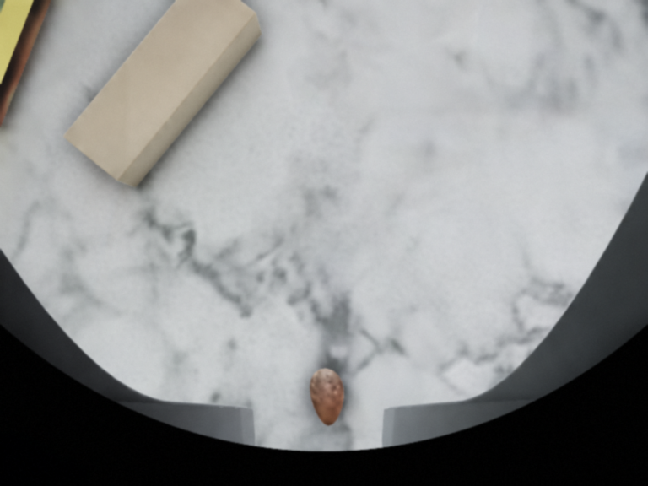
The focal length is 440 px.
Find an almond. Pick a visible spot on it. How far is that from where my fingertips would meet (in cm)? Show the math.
Where the fingertips would meet: pixel (318, 423), depth ≈ 11.7 cm
Almond: pixel (323, 379), depth ≈ 15.5 cm
Ahead = object depth - fingertip depth = 15.5 - 11.7 = 3.8 cm
Right of the fingertips ≈ 0.1 cm
Down from the fingertips ≈ 0.0 cm
Straight-line distance = √(ahead² + right² + down²) = √(3.8² + 0.1² + 0.0²) = 3.8 cm
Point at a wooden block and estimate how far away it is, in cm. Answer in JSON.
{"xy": [155, 101], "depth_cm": 15.1}
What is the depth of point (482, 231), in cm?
16.4
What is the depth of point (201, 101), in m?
0.16
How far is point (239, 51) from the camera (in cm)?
16.1
